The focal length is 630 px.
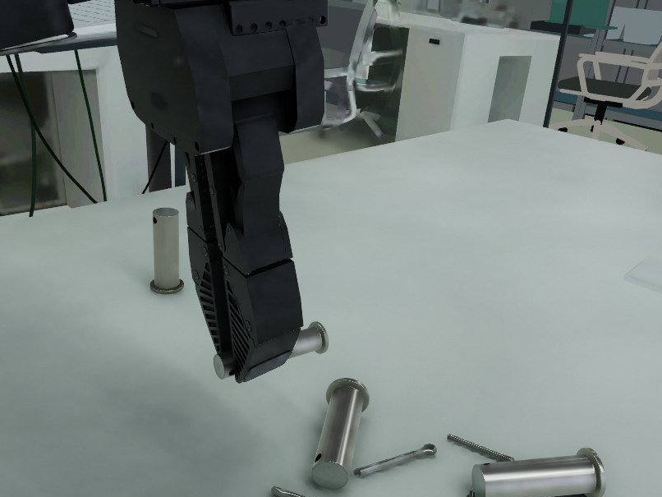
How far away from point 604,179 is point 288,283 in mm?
798

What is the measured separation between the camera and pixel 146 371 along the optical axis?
0.408 metres

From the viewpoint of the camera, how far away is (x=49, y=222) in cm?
61.4

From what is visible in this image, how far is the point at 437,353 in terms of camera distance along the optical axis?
0.457 metres

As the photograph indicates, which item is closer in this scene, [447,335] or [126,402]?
[126,402]

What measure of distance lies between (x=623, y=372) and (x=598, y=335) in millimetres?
52

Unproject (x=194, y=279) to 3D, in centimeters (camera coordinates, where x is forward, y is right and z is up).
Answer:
(34.0, -7.3, -1.7)

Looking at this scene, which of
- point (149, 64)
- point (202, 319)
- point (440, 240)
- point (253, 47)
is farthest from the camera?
point (440, 240)

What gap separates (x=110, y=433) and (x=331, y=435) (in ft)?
0.405

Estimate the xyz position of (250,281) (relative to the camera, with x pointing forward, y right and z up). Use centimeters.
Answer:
(27.8, -3.5, -1.4)

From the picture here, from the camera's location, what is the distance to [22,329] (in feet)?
1.447

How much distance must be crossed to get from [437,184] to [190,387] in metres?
0.533

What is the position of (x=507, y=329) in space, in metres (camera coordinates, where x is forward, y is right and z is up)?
(0.498, 0.140, -0.065)

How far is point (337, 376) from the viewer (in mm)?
420

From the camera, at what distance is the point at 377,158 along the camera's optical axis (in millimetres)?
940

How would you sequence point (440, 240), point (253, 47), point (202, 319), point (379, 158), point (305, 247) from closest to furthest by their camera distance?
point (253, 47) → point (202, 319) → point (305, 247) → point (440, 240) → point (379, 158)

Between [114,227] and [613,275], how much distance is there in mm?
490

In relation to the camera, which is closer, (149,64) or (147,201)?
(149,64)

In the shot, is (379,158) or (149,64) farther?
(379,158)

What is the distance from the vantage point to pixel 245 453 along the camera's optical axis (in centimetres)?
34.7

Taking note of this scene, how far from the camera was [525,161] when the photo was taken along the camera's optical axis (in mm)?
1005

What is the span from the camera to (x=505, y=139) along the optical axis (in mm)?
1143

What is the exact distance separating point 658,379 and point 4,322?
466 millimetres
